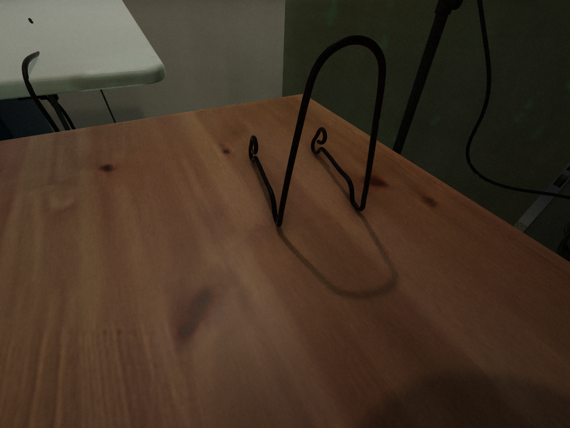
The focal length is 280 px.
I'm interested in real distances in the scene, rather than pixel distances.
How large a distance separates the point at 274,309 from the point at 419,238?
5.25 inches

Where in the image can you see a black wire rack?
(381, 86)

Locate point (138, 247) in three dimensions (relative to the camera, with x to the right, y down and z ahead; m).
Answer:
(-0.108, 0.025, 0.205)

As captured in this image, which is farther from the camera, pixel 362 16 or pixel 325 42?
pixel 325 42

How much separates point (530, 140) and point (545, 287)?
0.72 meters

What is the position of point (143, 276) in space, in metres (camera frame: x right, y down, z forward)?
(-0.096, 0.042, 0.187)

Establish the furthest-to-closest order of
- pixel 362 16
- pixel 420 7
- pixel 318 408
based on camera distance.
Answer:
pixel 362 16
pixel 420 7
pixel 318 408

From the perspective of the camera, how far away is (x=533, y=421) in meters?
0.14

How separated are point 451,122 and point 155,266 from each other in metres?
0.86

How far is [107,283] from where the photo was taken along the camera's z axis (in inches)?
7.16

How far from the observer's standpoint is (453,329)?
6.66 inches

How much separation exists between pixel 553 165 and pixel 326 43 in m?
0.70

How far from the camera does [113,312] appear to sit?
0.17 m

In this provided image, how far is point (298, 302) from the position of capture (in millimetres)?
178

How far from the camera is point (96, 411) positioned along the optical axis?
0.13m

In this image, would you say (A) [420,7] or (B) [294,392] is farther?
(A) [420,7]

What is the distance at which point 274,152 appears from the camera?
31.5 centimetres

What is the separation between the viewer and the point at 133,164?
11.27 inches
